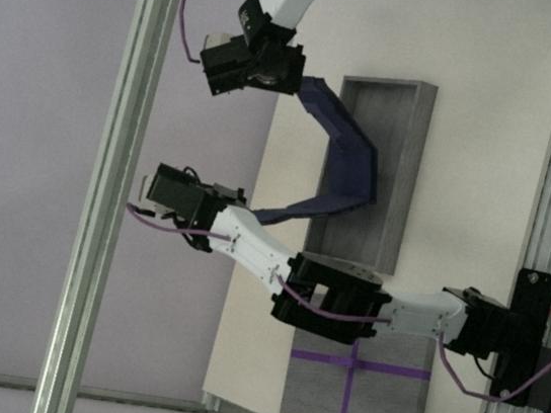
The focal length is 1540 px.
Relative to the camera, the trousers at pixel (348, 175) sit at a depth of 2.6 meters.
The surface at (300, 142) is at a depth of 2.8 meters.
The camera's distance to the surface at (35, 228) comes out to 2.6 meters.
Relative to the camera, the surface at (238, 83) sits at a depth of 2.3 meters.
